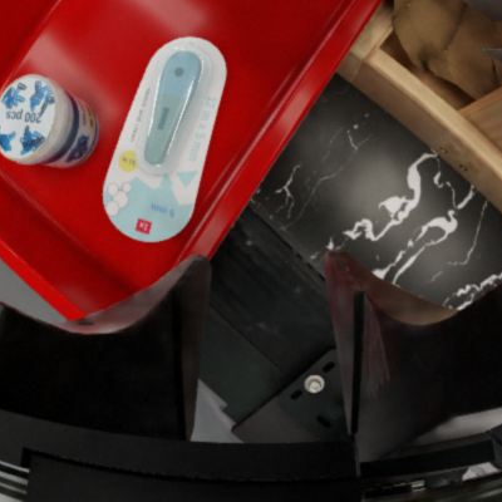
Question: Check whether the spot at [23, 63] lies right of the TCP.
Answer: No.

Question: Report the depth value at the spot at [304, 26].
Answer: Maybe 306 millimeters.

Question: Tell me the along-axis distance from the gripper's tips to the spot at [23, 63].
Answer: The spot at [23, 63] is 227 millimeters ahead.

